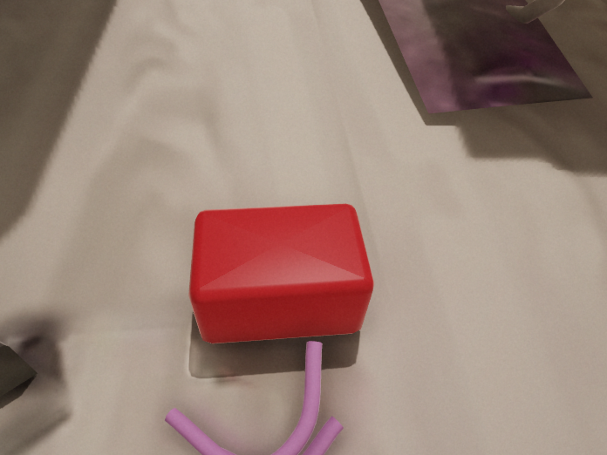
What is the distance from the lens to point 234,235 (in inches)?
6.75

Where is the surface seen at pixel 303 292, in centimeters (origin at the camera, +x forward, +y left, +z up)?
(15.8, 0.0, -2.4)

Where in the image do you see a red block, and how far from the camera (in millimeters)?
(330,291), 159 millimeters

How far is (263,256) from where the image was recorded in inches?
6.51

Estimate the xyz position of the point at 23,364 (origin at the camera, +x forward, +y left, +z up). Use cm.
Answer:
(16.5, 10.8, -5.3)

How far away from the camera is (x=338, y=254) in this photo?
0.168m

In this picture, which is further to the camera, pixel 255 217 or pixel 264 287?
pixel 255 217

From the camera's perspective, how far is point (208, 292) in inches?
6.10

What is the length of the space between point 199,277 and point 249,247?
0.075ft

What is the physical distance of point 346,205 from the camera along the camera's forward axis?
186 millimetres

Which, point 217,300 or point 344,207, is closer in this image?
point 217,300

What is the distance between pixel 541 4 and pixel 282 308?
13.05 inches

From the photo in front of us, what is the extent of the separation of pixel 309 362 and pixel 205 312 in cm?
4.3

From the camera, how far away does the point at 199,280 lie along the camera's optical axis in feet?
0.516

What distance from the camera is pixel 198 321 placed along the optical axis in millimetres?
166

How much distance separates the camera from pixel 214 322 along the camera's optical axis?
0.545 feet
